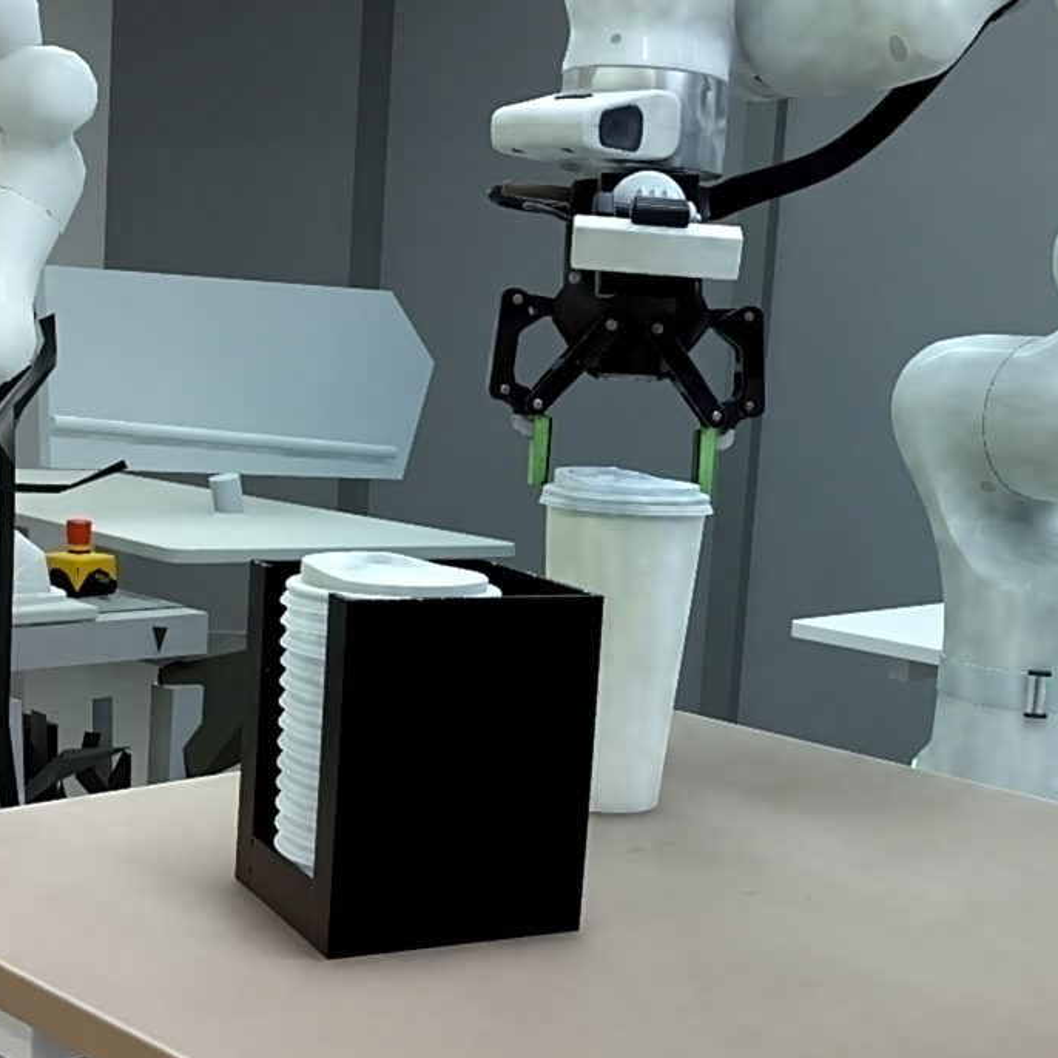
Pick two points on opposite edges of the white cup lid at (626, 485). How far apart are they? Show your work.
True size: about 7.6 cm
Edges: (555, 480), (699, 492)
Size in pixels = sqrt((699 - 555)^2 + (492 - 480)^2) = 144 px
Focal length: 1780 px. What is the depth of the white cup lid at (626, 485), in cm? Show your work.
Depth = focal length * true size / size in pixels = 1780 * 7.6 / 144 = 93.9 cm
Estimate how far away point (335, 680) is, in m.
0.679
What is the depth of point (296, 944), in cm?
70.3
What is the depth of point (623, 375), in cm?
94.9
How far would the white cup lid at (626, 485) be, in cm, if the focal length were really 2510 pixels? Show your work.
Depth = focal length * true size / size in pixels = 2510 * 7.6 / 144 = 132.5 cm
